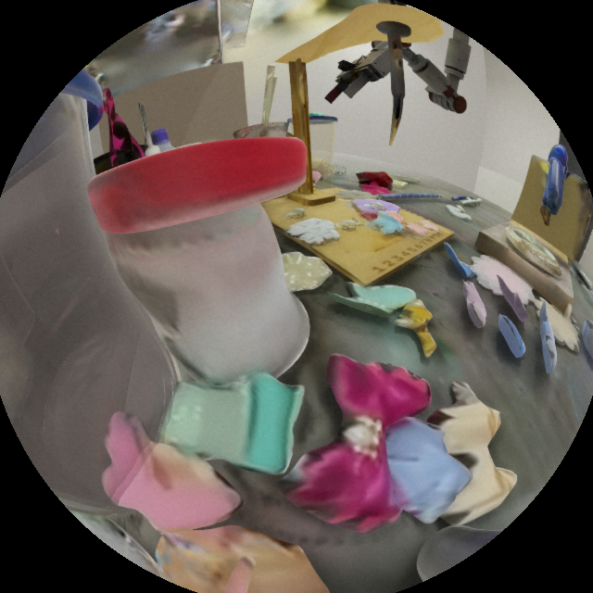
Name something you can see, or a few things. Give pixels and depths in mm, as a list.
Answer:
- small cream bow [470, 437]: 39 mm
- white flower [324, 230]: 137 mm
- magenta bow [352, 468]: 38 mm
- mint ribbon [208, 418]: 48 mm

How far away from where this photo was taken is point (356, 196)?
0.20 metres

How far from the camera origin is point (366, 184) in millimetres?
243

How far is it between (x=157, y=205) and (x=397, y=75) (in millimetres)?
145

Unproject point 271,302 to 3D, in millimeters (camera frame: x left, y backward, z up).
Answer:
(7, -61, -2)

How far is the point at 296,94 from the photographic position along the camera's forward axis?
13.9cm

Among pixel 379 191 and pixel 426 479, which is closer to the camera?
pixel 426 479

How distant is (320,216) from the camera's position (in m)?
0.17

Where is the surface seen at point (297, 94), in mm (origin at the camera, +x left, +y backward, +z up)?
(-1, -140, 190)

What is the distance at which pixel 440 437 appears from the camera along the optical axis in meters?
0.04

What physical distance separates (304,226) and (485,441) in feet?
0.49

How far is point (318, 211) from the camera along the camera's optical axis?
0.17 m

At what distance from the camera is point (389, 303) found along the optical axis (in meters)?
0.09

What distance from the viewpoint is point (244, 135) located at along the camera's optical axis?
0.27 meters

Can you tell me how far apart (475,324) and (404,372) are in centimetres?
4.3

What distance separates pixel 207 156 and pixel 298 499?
0.215 ft

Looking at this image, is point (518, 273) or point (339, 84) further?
point (339, 84)

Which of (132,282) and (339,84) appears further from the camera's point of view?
(339,84)
